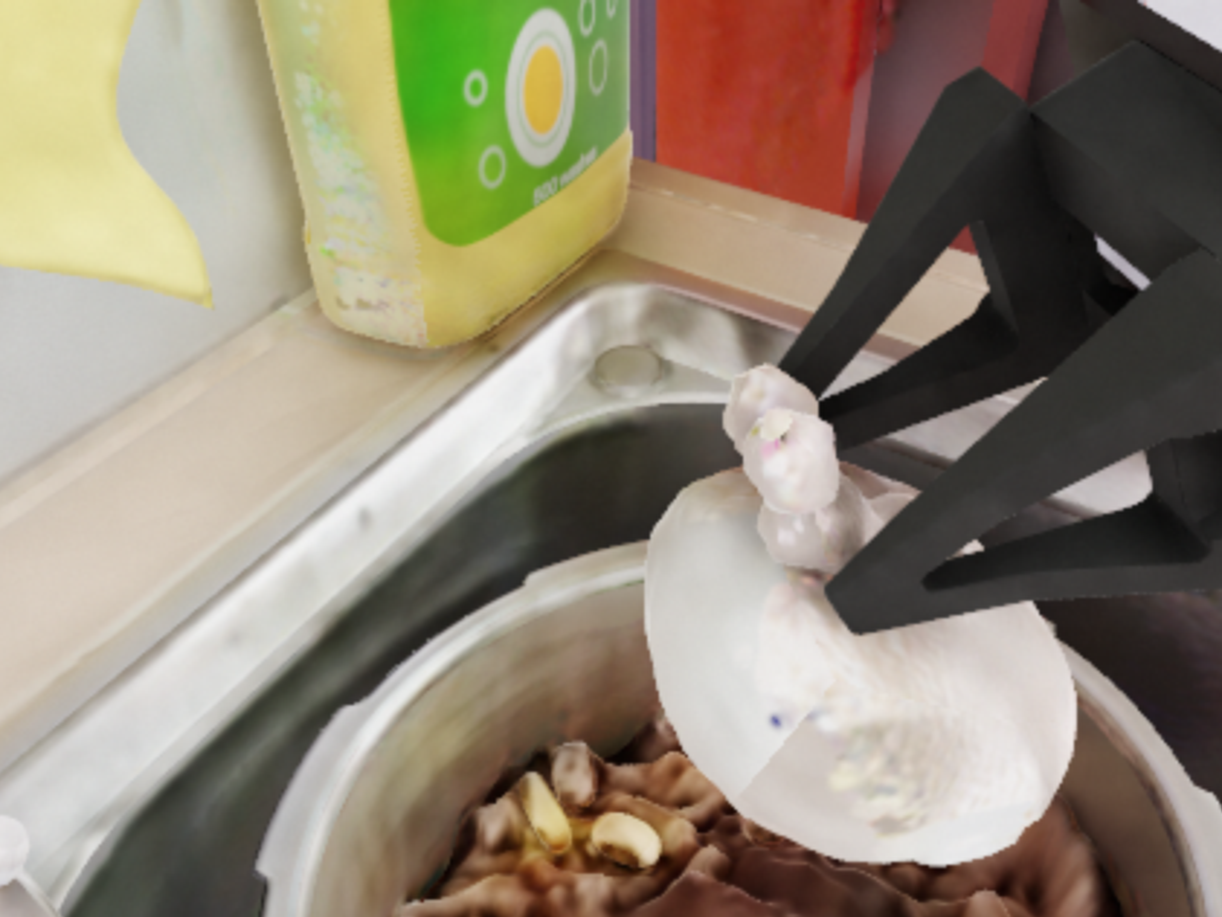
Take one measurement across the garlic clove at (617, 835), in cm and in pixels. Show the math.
Actual size: about 2.5 cm
Endpoints: (595, 824), (658, 855)
Size in the image = sqrt((658 - 595)^2 + (855 - 824)^2) = 70 px
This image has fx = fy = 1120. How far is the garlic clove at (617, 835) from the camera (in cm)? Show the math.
Depth = focal length * actual size / size in the image = 1120 * 2.5 / 70 = 40.0 cm
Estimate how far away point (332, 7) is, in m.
0.330
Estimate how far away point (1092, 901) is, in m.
0.359
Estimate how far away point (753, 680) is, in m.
0.196
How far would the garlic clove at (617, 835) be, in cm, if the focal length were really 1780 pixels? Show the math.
Depth = focal length * actual size / size in the image = 1780 * 2.5 / 70 = 63.6 cm
